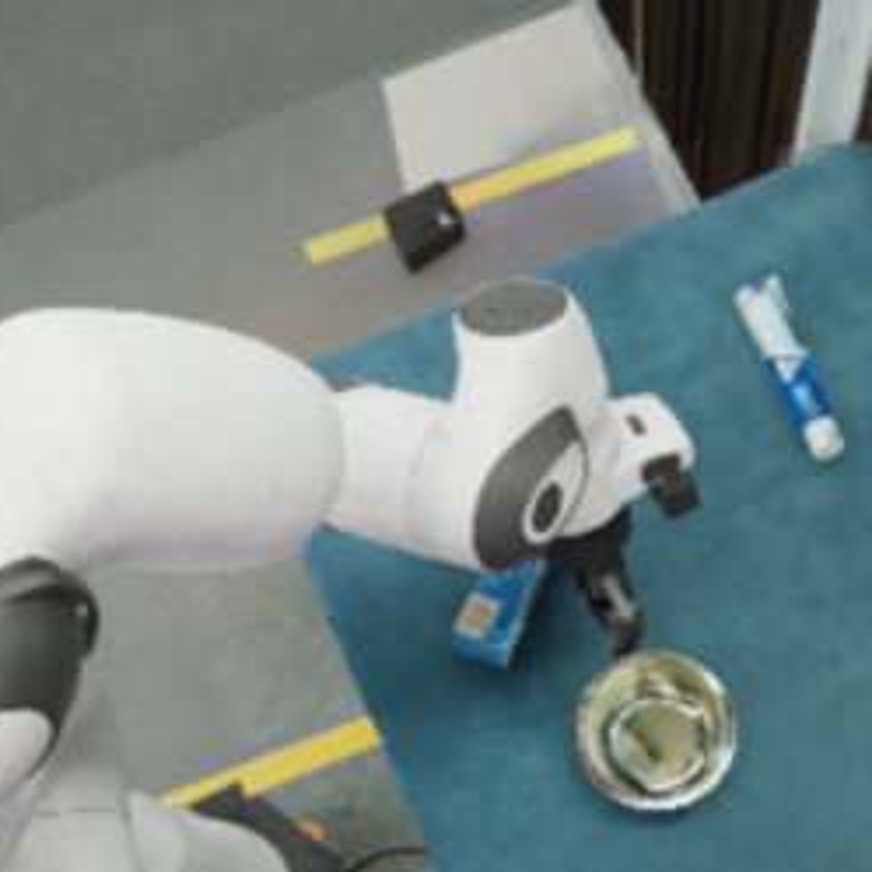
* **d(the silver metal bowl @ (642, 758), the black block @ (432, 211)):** 1.26 metres.
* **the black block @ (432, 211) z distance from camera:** 2.17 metres.
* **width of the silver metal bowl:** 0.13 metres.
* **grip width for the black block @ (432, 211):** 0.12 metres.
